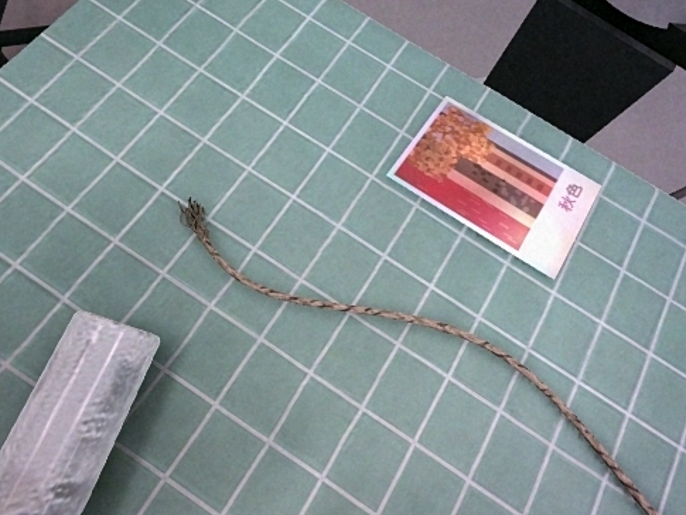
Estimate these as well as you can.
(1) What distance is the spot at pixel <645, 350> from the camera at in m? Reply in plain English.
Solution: Somewhere near 0.28 m.
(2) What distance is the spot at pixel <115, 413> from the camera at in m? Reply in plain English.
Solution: Somewhere near 0.19 m.
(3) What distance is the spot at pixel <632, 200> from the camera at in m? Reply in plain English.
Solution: Somewhere near 0.32 m.
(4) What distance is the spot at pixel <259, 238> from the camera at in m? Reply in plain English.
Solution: Somewhere near 0.27 m.
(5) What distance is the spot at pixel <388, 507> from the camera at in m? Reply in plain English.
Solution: Somewhere near 0.23 m.
